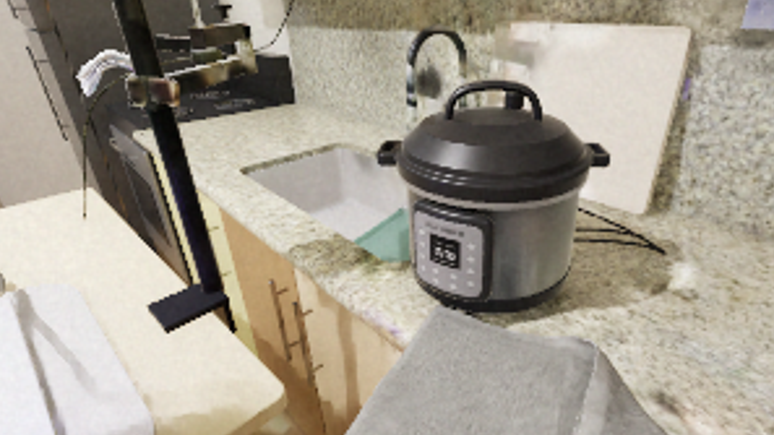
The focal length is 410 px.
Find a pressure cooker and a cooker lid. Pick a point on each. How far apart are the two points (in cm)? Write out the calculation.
Pressure cooker: pixel (459, 274), depth ≈ 52.9 cm
Cooker lid: pixel (457, 147), depth ≈ 49.8 cm
Offset in the image plane ≈ 16.0 cm
Depth offset = 52.9 - 49.8 = 3.1 cm
Straight-line distance = sqrt(offset in the image plane^2 + depth offset^2) = sqrt(16.0^2 + 3.1^2) = 16.3 cm
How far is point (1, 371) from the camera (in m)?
0.46
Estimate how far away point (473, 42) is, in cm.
108.6
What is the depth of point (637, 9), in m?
0.79
